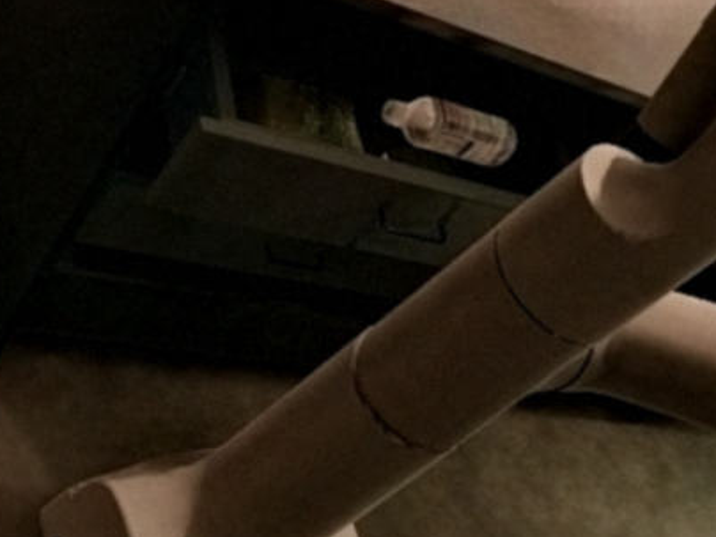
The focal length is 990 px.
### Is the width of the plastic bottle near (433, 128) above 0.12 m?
nope

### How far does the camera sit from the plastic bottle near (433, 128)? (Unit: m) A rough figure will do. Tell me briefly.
Somewhere near 1.3 m.

